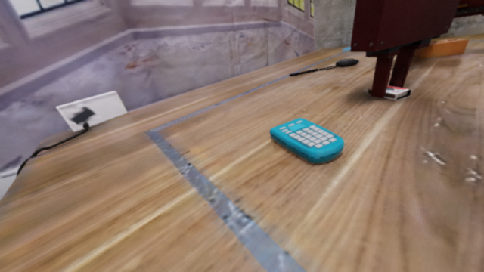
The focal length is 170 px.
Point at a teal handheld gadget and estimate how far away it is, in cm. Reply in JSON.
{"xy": [329, 146], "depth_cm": 19.7}
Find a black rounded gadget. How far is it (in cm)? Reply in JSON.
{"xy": [355, 61], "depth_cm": 59.2}
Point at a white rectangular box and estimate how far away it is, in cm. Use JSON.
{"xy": [83, 107], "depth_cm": 46.5}
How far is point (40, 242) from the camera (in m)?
0.170
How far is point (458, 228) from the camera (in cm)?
12.1
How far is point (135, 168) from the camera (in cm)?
25.8
